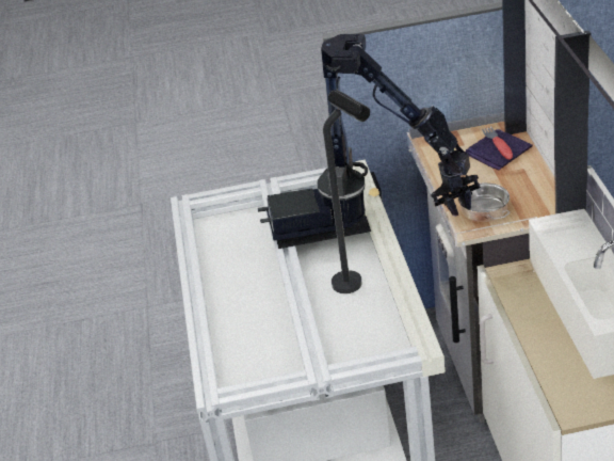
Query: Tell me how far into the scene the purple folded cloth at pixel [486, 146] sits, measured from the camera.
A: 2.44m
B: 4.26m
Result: A
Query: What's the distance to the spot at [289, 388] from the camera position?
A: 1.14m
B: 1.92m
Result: B
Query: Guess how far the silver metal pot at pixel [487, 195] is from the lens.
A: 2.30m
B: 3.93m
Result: A
